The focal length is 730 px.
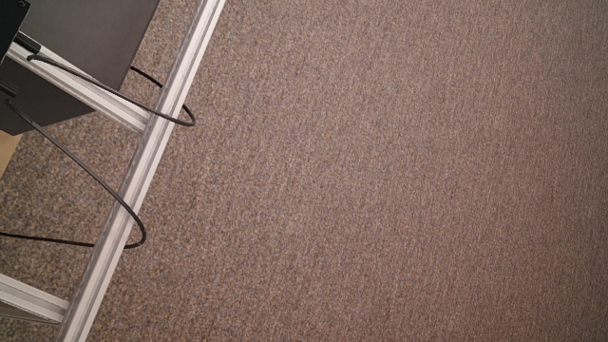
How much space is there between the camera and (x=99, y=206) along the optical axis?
1240 millimetres

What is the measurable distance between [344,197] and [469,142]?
525mm

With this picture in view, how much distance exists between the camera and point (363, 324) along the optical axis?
1.656 meters

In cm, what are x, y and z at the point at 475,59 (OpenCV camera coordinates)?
(48.1, -31.3, 205.6)

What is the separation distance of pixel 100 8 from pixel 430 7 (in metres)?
1.303

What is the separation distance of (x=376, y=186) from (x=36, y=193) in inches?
32.19

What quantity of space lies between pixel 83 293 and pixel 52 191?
582mm

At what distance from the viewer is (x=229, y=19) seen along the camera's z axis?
146.6cm

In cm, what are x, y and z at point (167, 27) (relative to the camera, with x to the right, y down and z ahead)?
(-25.4, -26.8, 136.4)

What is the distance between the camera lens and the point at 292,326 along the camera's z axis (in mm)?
1511

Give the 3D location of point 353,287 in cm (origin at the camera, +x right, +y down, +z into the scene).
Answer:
(11.2, 26.1, 164.5)

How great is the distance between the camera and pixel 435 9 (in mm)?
1947

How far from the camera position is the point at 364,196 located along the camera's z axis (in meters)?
1.694

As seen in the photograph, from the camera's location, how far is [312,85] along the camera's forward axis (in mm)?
1609

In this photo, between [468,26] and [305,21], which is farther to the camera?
[468,26]

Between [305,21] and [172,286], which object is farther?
[305,21]

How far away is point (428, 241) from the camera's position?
6.049ft

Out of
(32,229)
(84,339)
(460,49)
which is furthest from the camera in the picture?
(460,49)

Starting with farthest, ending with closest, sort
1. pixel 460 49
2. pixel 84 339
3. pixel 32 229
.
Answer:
pixel 460 49, pixel 32 229, pixel 84 339

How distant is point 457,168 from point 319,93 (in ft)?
1.726

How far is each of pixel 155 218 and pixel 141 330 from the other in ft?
0.646

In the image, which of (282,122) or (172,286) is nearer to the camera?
(172,286)

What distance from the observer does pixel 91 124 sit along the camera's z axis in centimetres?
124.3
